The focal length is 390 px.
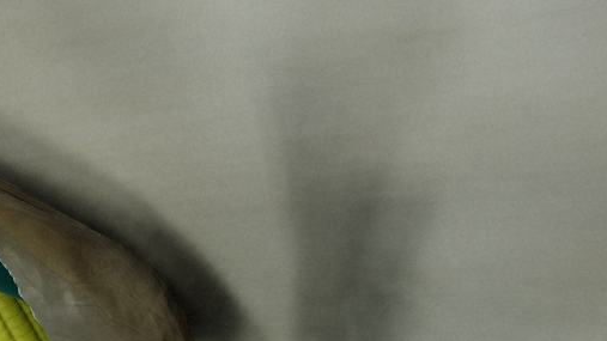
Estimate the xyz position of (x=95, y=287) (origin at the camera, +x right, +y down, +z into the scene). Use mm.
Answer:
(-61, 35, 113)

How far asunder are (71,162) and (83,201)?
0.02 m

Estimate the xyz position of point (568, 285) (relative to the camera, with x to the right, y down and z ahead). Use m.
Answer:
(0.087, 0.038, 0.127)

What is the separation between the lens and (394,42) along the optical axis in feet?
0.31

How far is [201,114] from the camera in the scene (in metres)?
0.11

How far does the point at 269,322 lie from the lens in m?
0.16

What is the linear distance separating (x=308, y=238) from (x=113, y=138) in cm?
6.9

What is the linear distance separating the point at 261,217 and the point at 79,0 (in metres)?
0.08

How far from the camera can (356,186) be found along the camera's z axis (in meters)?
0.12

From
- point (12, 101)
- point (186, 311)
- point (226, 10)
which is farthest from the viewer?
point (186, 311)

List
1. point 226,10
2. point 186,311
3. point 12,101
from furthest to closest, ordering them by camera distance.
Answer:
point 186,311 > point 12,101 > point 226,10

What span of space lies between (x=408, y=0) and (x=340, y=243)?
0.07m

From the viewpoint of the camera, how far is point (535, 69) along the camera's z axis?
9.5 cm

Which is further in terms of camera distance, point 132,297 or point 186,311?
point 186,311

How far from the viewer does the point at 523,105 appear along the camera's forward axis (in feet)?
0.33

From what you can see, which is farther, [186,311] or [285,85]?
[186,311]

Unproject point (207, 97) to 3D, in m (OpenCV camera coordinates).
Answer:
(-0.026, -0.020, 0.109)

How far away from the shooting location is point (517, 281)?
12.9 cm

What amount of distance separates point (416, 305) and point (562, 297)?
1.88 inches

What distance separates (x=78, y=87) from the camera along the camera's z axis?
0.11 meters

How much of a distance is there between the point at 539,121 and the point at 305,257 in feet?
0.27

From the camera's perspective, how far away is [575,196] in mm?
110

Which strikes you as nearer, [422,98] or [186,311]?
[422,98]
